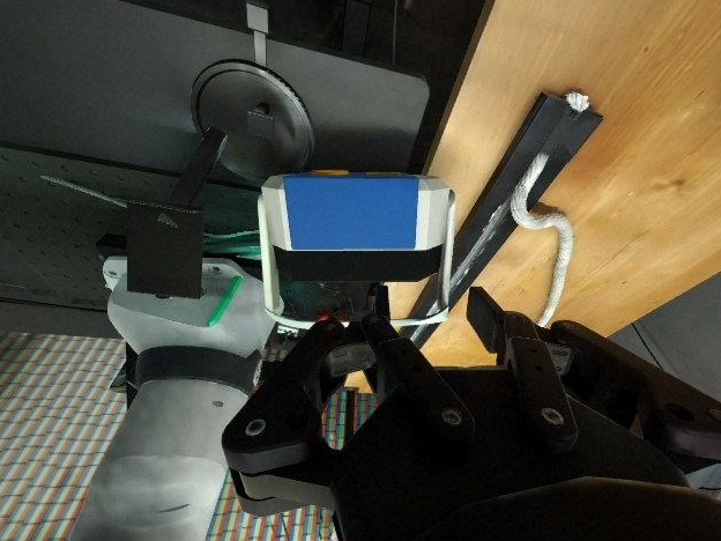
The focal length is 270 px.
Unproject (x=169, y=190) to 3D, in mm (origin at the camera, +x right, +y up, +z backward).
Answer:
(-216, 93, -340)

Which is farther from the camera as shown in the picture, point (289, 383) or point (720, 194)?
point (720, 194)

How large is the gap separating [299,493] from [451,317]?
54.6cm

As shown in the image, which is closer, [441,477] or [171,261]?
[441,477]

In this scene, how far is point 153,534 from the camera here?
0.27 m

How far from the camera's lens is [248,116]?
0.773 feet

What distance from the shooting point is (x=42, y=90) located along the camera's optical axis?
27.9cm

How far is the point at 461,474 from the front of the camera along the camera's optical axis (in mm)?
59

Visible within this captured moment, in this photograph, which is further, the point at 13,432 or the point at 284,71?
the point at 13,432

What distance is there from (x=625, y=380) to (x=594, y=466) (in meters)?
0.04

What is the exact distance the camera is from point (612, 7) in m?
0.21

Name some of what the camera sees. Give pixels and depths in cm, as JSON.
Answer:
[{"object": "white braided cord", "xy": [521, 214], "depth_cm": 31.7}, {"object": "black channel strip", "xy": [473, 247], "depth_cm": 41.0}]

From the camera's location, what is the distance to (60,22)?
9.45 inches

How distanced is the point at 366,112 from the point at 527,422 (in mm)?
287

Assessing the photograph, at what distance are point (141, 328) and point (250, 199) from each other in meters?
0.19

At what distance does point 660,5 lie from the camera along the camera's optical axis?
20.5 centimetres

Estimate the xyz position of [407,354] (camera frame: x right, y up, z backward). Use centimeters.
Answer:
(1.6, -2.7, -8.8)

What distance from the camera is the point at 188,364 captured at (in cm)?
31.0
